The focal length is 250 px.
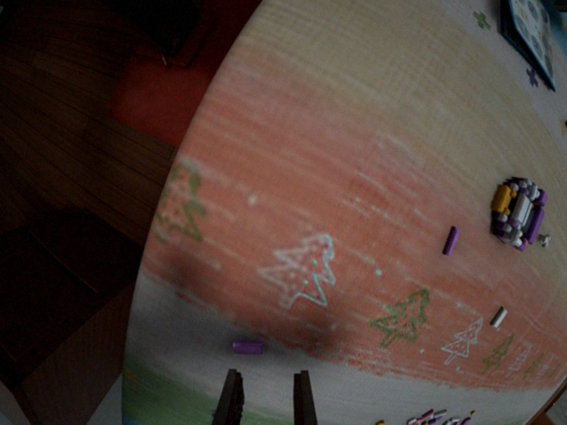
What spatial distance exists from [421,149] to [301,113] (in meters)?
0.061

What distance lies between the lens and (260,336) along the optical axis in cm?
12.4

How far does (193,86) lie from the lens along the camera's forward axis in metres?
0.538

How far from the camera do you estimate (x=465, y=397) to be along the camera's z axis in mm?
146

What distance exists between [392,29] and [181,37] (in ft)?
1.921

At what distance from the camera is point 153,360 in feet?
0.426

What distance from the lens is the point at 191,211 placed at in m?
0.111

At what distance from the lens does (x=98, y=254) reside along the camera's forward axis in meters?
0.669

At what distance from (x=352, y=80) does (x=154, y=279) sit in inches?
5.57

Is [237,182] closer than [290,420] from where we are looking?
Yes

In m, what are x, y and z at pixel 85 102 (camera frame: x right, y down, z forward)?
(-0.888, -0.491, 0.778)

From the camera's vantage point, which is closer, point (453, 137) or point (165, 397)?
point (453, 137)

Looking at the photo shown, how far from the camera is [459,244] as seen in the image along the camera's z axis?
0.377ft

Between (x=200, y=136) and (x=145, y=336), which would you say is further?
(x=145, y=336)

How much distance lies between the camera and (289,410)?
138 millimetres

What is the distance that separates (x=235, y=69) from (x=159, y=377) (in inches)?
7.78

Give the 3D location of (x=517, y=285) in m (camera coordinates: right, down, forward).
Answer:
(0.180, 0.056, 0.122)
